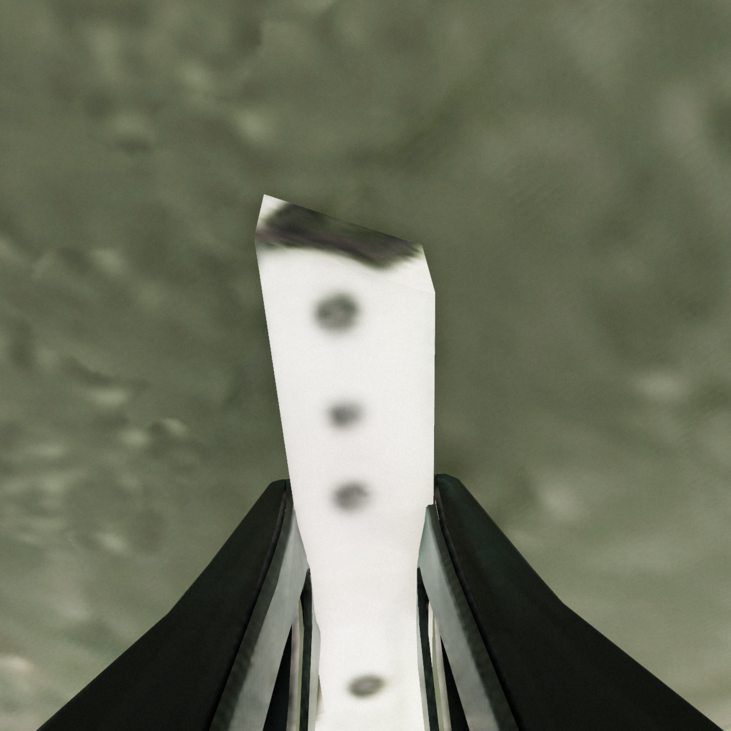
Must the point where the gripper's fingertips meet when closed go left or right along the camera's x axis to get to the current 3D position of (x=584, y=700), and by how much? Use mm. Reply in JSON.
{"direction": "right", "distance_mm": 16}

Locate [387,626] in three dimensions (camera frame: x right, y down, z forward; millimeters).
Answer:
(3, 36, 99)

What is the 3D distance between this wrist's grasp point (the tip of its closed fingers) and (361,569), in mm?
8

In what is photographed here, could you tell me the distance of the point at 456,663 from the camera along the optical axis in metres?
0.066

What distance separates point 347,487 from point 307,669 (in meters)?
0.023

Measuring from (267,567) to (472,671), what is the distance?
25mm

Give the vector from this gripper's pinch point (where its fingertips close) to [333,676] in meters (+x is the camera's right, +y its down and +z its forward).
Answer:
(-0.004, 0.024, 0.005)

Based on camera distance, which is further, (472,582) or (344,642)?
(344,642)

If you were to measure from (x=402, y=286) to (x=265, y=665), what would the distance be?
0.037 m

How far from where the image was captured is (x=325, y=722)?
11.1 centimetres

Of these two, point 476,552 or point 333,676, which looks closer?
point 476,552

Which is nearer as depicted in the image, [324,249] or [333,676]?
[324,249]

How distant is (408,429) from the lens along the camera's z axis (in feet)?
0.267

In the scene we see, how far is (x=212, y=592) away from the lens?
0.068 metres

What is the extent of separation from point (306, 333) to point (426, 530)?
1.15 inches

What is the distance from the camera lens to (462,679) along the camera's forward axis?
0.207 ft

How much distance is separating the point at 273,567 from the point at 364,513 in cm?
1.8

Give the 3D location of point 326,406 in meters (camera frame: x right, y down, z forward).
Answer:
(-0.004, 0.005, 0.079)

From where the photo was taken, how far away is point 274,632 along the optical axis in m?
0.068

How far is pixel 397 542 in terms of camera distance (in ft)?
0.298

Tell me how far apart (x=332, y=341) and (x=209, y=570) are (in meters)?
0.026

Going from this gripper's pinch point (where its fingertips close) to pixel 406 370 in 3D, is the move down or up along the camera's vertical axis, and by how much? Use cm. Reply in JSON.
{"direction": "up", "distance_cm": 2.0}

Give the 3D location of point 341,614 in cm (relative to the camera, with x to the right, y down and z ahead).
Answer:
(-0.3, 3.4, 9.8)

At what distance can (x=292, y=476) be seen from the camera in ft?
0.277

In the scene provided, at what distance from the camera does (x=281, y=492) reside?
0.306ft
